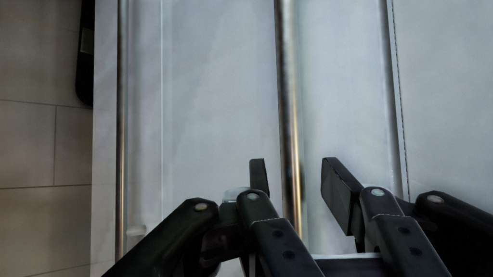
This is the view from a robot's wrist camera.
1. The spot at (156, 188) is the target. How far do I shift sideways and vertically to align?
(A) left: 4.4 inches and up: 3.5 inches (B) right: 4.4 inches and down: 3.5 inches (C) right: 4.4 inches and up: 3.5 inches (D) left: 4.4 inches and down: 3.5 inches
D
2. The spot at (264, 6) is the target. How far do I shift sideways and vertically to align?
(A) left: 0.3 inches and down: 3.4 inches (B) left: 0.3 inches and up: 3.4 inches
B
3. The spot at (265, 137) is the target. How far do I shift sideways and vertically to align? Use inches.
left: 0.3 inches and up: 0.1 inches
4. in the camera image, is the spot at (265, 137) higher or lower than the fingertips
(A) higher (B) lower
A
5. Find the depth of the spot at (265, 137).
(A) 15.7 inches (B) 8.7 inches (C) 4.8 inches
B
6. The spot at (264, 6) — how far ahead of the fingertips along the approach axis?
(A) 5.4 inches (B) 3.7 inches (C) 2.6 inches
B
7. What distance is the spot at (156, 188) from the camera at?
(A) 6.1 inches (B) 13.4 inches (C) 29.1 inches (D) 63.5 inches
B
